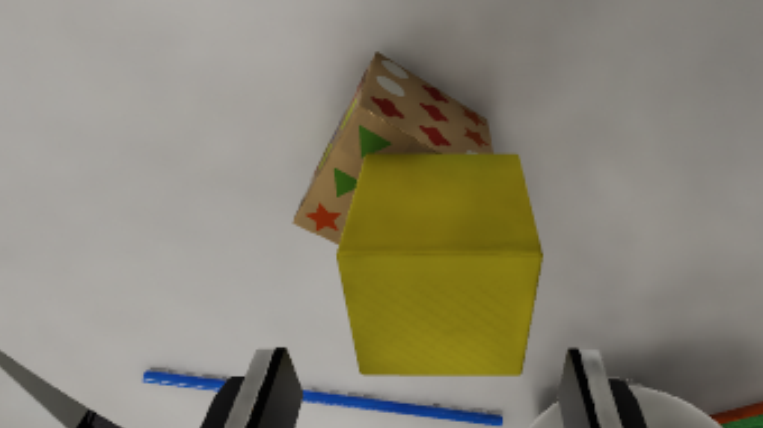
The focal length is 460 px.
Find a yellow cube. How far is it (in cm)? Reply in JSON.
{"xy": [436, 231], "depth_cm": 11.5}
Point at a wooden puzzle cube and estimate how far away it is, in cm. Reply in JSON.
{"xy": [420, 122], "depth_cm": 15.5}
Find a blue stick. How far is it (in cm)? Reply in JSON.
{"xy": [375, 404], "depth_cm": 32.6}
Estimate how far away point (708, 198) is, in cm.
22.2
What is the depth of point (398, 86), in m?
0.165
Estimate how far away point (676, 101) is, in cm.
19.2
